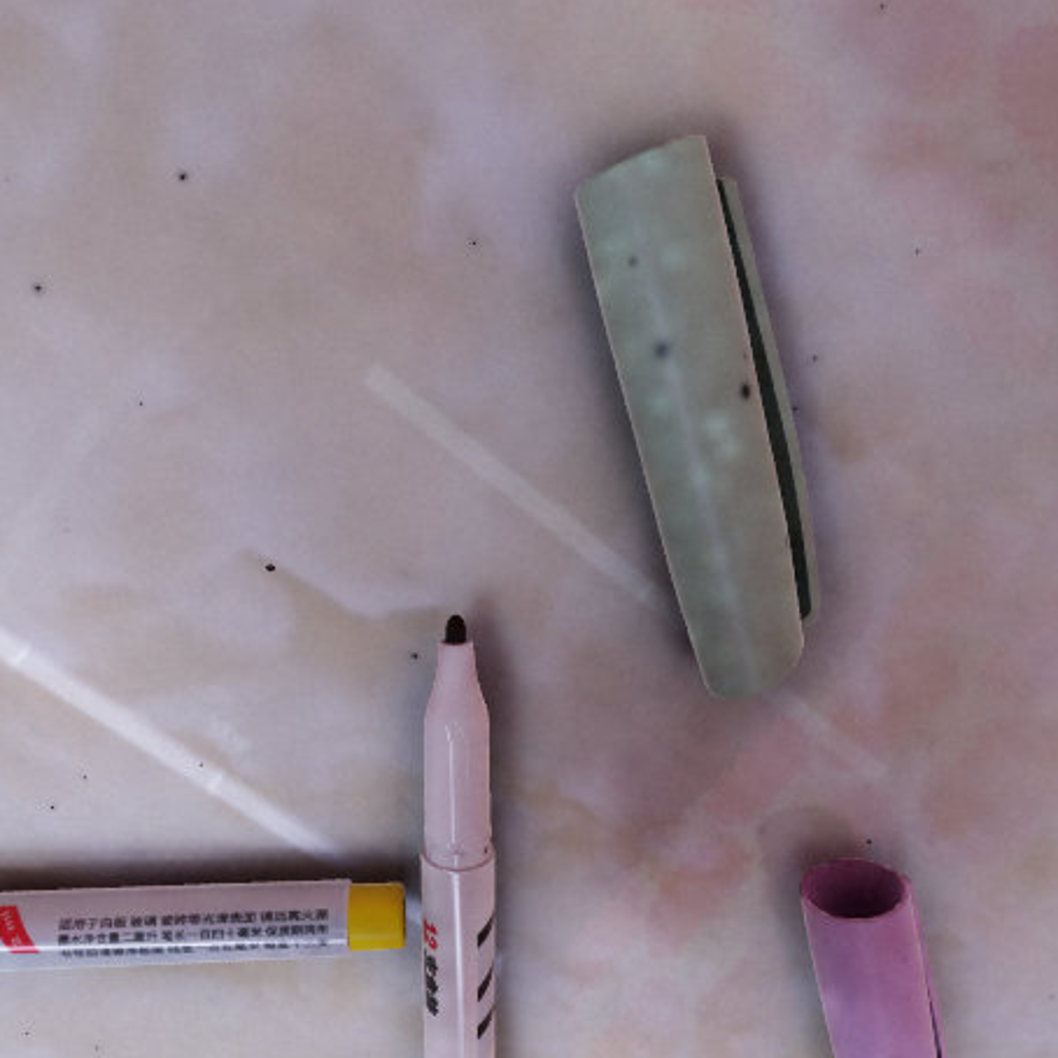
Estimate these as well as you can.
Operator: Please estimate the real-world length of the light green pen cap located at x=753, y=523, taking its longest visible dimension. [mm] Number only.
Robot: 56
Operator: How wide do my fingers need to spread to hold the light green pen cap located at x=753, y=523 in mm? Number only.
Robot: 17
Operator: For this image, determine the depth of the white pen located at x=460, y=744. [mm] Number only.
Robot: 96
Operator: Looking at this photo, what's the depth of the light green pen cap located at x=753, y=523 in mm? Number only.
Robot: 83
